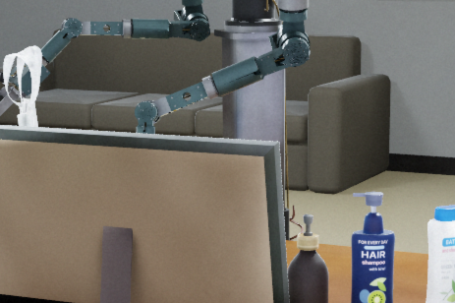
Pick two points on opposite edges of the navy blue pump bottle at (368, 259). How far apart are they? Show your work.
Physical size ≈ 7.5 cm
Endpoints: (352, 259), (394, 260)
Size in pixels = √((394 - 352)² + (260 - 259)²) = 42 px
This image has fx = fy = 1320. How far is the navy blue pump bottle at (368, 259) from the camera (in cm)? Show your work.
Depth = focal length · physical size / size in pixels = 1320 · 7.5 / 42 = 235.7 cm
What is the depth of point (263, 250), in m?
2.27
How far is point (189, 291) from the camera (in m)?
2.37
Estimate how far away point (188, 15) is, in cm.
352.7
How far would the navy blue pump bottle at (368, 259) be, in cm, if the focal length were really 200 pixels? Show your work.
Depth = focal length · physical size / size in pixels = 200 · 7.5 / 42 = 35.7 cm
